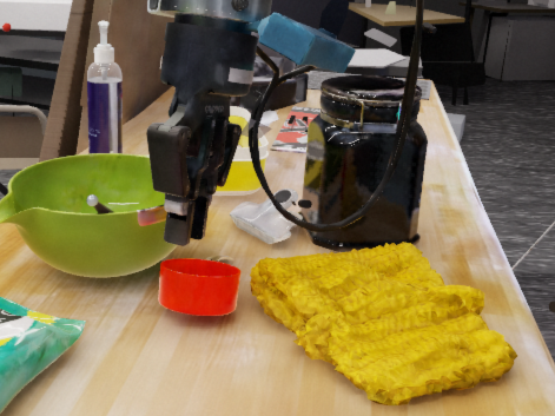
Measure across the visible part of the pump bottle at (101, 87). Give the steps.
Actual size ≈ 4.8 cm
Opposite edges: (87, 87), (122, 87)
Apparent size = 122 - 87 = 35 px
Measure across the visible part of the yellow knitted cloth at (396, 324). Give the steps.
Actual size ≈ 19.4 cm
Opposite edges: (298, 255), (478, 382)
Apparent size = sqrt((478 - 298)^2 + (382 - 255)^2) = 220 px
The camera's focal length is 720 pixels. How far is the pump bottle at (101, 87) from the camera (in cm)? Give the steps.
Depth = focal length * actual size / apparent size = 720 * 4.8 / 35 = 98.7 cm
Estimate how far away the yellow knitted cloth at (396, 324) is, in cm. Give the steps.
Depth = focal length * actual size / apparent size = 720 * 19.4 / 220 = 63.5 cm
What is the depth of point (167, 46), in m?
0.56
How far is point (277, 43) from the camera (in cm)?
50.0
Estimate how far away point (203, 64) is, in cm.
54.8
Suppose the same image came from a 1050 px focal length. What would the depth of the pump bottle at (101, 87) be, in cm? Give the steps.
Depth = focal length * actual size / apparent size = 1050 * 4.8 / 35 = 144.0 cm
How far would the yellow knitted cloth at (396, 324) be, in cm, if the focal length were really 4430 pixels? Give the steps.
Depth = focal length * actual size / apparent size = 4430 * 19.4 / 220 = 390.6 cm
